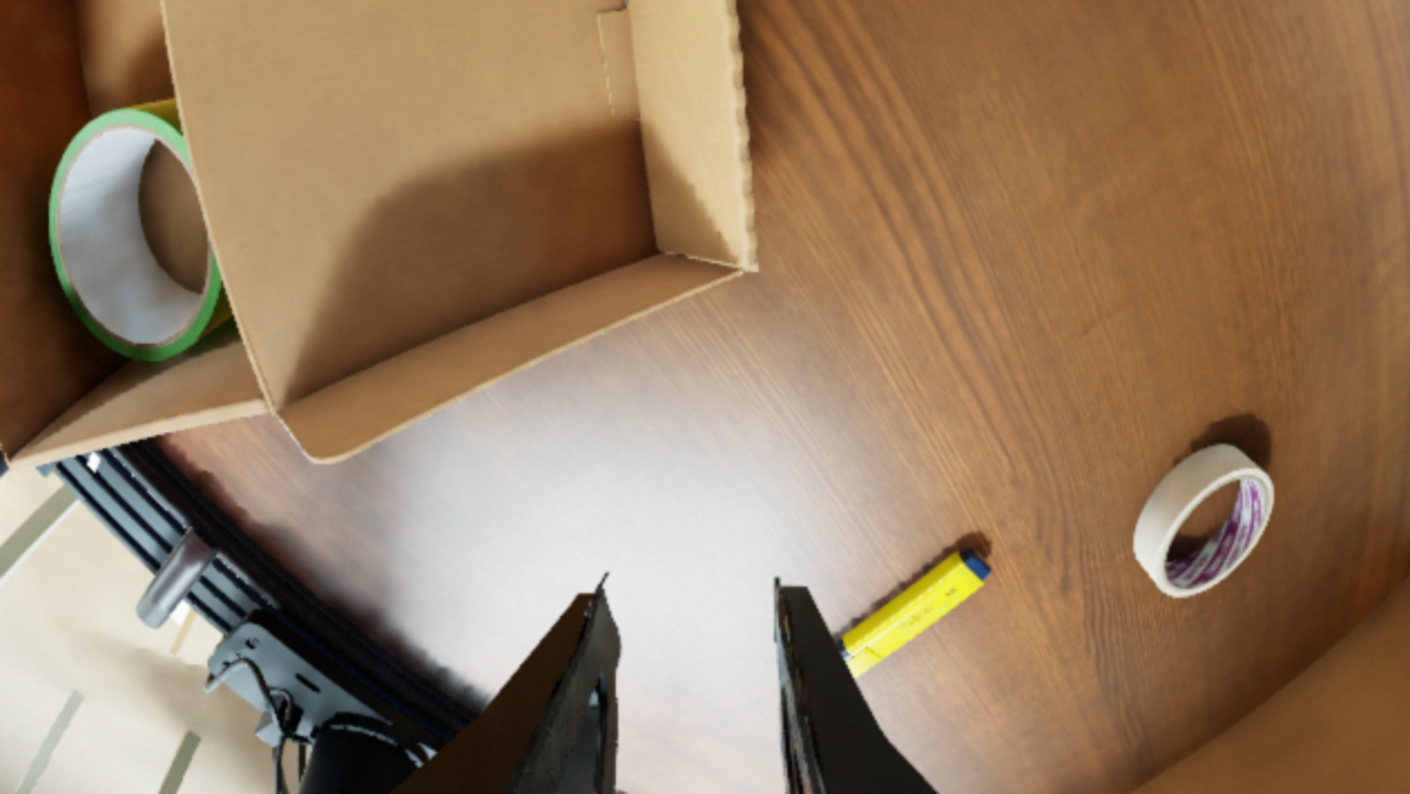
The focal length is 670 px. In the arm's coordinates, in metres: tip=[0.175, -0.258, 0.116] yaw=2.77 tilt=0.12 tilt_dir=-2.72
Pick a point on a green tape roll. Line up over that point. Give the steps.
Green tape roll: pixel (110, 166)
Spot straight below the gripper: (675, 291)
Error right in the image ~ -0.213 m
Error up in the image ~ 0.081 m
Image right, in the arm's axes = (cos(yaw), sin(yaw)) = (cos(2.77), sin(2.77)) = (-0.932, 0.363)
Image up, in the arm's axes = (-sin(yaw), cos(yaw)) = (-0.363, -0.932)
Move = error right * image right + error up * image up = -0.213 * (-0.932, 0.363) + 0.081 * (-0.363, -0.932) = (0.169, -0.153) m
Target = tip + move = (0.175, -0.258) + (0.169, -0.153) = (0.344, -0.411) m
Length of the move = sqrt(0.169**2 + (-0.153)**2) = 0.228 m
Lined up already (within 0.02 m)? 0.228 >= 0.02, so no
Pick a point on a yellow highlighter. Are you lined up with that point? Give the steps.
Yellow highlighter: pixel (904, 625)
Spot straight below the gripper: (675, 291)
Error right in the image ~ 0.108 m
Error up in the image ~ -0.168 m
Image right, in the arm's axes = (cos(yaw), sin(yaw)) = (cos(2.77), sin(2.77)) = (-0.932, 0.363)
Image up, in the arm's axes = (-sin(yaw), cos(yaw)) = (-0.363, -0.932)
Move = error right * image right + error up * image up = 0.108 * (-0.932, 0.363) + (-0.168) * (-0.363, -0.932) = (-0.040, 0.196) m
Target = tip + move = (0.175, -0.258) + (-0.040, 0.196) = (0.135, -0.062) m
Length of the move = sqrt((-0.040)**2 + 0.196**2) = 0.200 m
Lined up (within 0.02 m)? 0.200 >= 0.02, so no
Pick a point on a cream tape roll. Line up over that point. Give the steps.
Cream tape roll: pixel (1188, 578)
Spot straight below the gripper: (675, 291)
Error right in the image ~ 0.293 m
Error up in the image ~ -0.162 m
Image right, in the arm's axes = (cos(yaw), sin(yaw)) = (cos(2.77), sin(2.77)) = (-0.932, 0.363)
Image up, in the arm's axes = (-sin(yaw), cos(yaw)) = (-0.363, -0.932)
Move = error right * image right + error up * image up = 0.293 * (-0.932, 0.363) + (-0.162) * (-0.363, -0.932) = (-0.214, 0.257) m
Target = tip + move = (0.175, -0.258) + (-0.214, 0.257) = (-0.039, -0.001) m
Length of the move = sqrt((-0.214)**2 + 0.257**2) = 0.334 m
Lined up already (within 0.02 m)? 0.334 >= 0.02, so no
